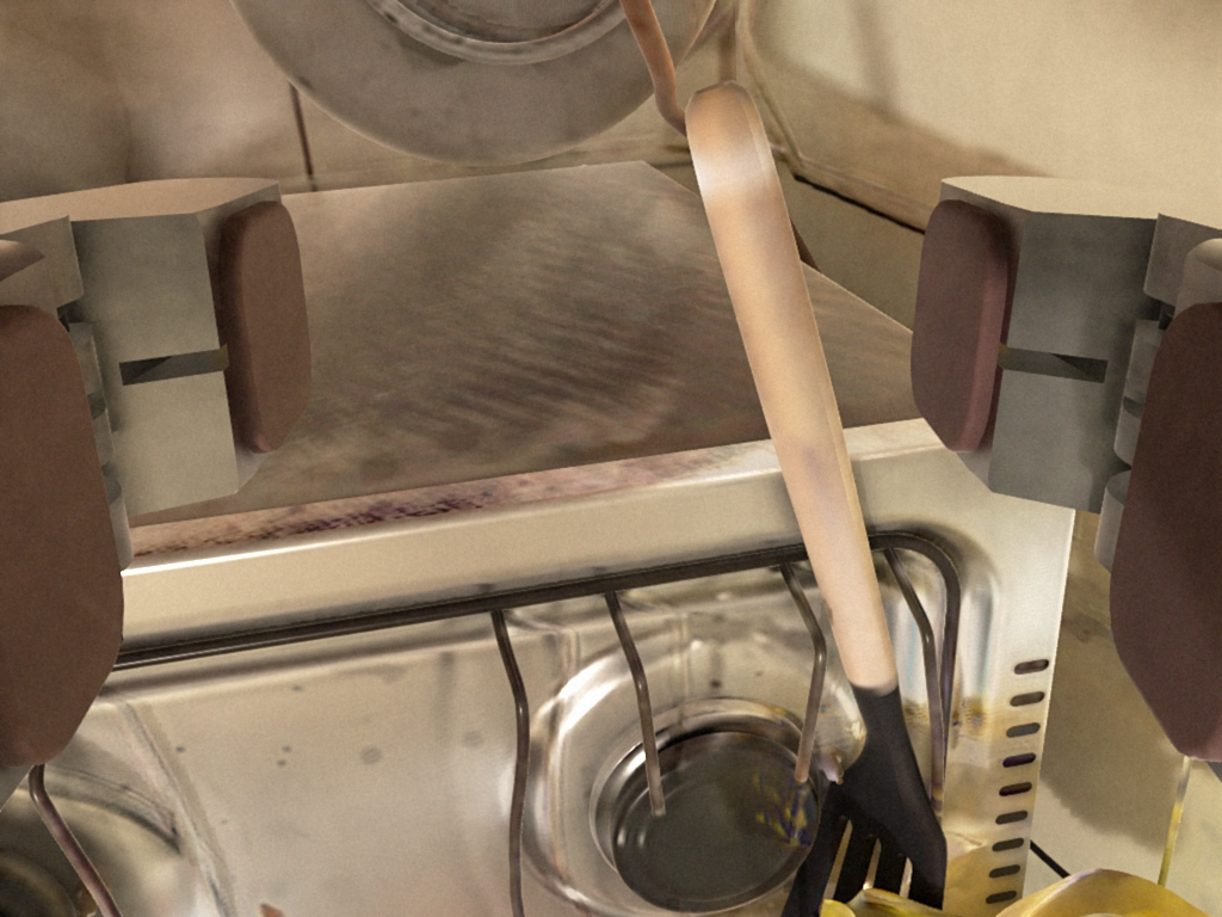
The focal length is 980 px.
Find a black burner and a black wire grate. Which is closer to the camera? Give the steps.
Black burner: pixel (739, 787), depth ≈ 31.2 cm
Black wire grate: pixel (623, 634), depth ≈ 28.0 cm
Compare the depths: 28.0 < 31.2
Closer: black wire grate
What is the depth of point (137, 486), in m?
0.111
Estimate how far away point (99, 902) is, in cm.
26.9
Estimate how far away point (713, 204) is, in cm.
24.0
